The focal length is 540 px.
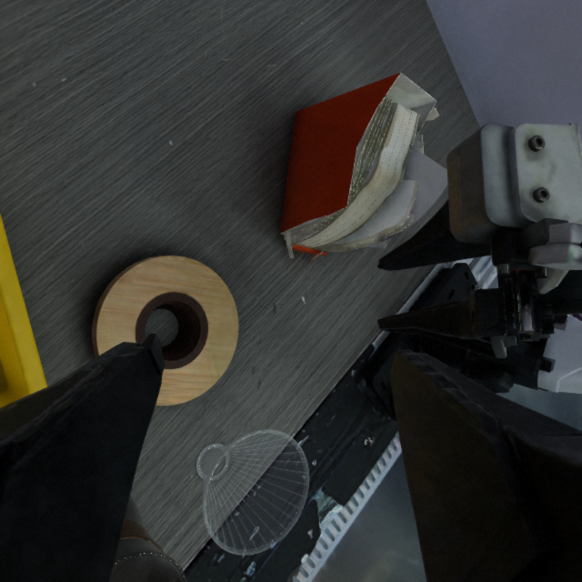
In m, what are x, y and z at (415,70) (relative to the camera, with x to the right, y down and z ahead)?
(0.143, -0.254, 0.621)

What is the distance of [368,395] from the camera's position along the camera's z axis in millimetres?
593

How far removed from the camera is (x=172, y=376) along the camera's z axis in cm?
43.3

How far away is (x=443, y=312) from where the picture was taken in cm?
30.3

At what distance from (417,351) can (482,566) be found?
0.51m

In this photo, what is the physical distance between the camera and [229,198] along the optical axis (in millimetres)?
489

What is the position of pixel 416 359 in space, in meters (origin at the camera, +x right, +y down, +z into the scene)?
(0.031, 0.017, 0.133)

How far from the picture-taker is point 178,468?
18.46 inches

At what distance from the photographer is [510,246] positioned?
0.670ft

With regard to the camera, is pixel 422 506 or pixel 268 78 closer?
pixel 422 506

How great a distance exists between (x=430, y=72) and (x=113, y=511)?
635 mm

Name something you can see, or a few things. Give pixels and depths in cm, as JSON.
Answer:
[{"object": "orange filter holder", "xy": [328, 138], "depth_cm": 46.9}, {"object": "wooden ring stand", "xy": [172, 290], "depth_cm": 43.1}, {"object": "clear dripper", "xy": [272, 494], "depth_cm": 45.9}, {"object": "coffee filter", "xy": [421, 167], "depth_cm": 44.5}]

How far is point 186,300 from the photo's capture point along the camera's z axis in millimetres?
438

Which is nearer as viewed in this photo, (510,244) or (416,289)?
(510,244)

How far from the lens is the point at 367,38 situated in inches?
22.77

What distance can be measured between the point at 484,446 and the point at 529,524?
0.62 inches

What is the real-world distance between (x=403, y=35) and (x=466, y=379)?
586 millimetres

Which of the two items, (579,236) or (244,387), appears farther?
(244,387)
